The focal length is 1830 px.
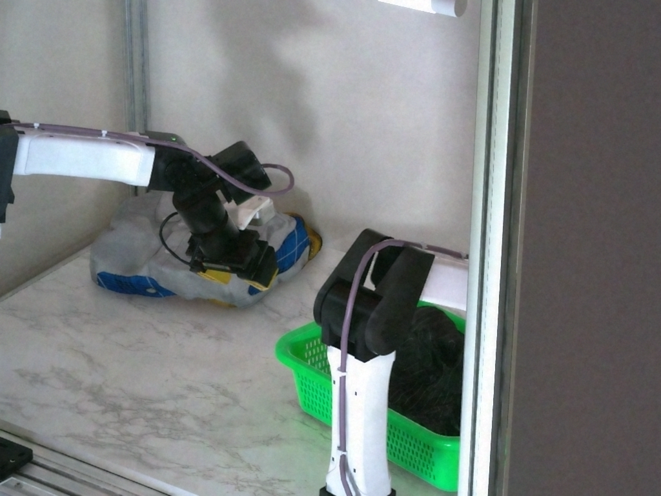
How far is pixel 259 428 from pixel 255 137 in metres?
0.662

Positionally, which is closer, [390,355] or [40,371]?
[390,355]

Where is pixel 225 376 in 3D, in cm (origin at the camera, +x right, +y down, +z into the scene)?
(-15.2, 18.6, 265.3)

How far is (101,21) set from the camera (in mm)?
3007

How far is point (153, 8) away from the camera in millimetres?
3043

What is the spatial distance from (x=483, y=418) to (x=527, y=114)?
0.914 feet

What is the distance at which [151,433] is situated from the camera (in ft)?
8.244

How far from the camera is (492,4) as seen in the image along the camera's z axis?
4.671ft

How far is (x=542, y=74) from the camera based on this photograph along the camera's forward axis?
147.5cm

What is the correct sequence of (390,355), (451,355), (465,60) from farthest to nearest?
(465,60)
(451,355)
(390,355)

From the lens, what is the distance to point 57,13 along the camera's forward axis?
2905 mm

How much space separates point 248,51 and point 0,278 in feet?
1.781

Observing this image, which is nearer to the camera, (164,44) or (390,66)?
(390,66)

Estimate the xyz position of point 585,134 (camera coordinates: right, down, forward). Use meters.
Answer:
(0.221, -0.099, 1.584)

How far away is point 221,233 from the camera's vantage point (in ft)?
7.982

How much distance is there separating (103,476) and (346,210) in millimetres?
726

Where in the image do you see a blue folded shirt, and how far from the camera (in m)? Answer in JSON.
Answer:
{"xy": [115, 283], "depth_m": 2.857}

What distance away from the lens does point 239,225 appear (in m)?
2.480
